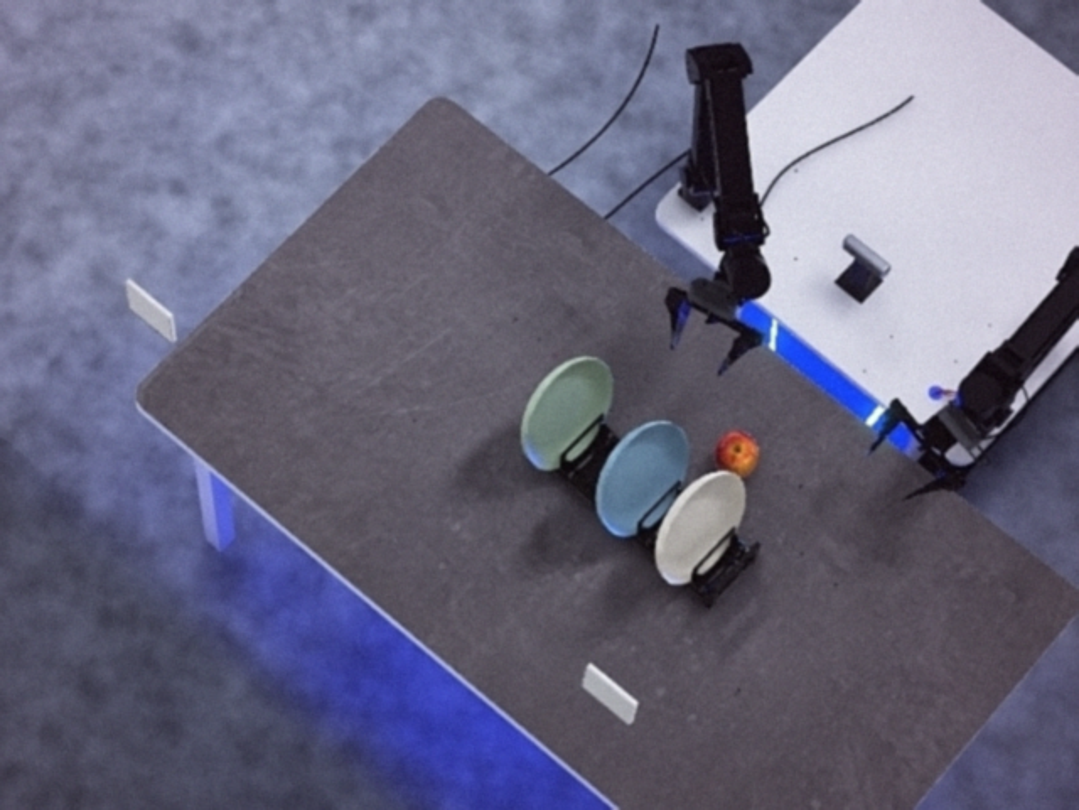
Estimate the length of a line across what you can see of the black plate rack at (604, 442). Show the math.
Real span ≈ 11.5 cm
Opposite edges: (572, 489), (615, 435)
Span in pixels = √((615 - 572)² + (489 - 435)²) = 69 px
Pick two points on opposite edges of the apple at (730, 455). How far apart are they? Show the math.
Real span ≈ 6.9 cm
Opposite edges: (714, 455), (758, 455)
Span in pixels = 758 - 714 = 44 px
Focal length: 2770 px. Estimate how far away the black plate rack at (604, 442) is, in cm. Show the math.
Distance from the camera = focal length · real span / span in pixels = 2770 · 11.5 / 69 = 461.7 cm
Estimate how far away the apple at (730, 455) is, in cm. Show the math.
Distance from the camera = focal length · real span / span in pixels = 2770 · 6.9 / 44 = 434.4 cm
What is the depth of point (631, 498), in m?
4.409
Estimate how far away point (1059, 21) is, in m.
5.766
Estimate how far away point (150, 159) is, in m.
5.513
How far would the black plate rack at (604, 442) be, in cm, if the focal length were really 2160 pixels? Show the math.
Distance from the camera = focal length · real span / span in pixels = 2160 · 11.5 / 69 = 360.0 cm
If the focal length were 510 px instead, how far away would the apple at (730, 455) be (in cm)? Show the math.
Distance from the camera = focal length · real span / span in pixels = 510 · 6.9 / 44 = 80.0 cm
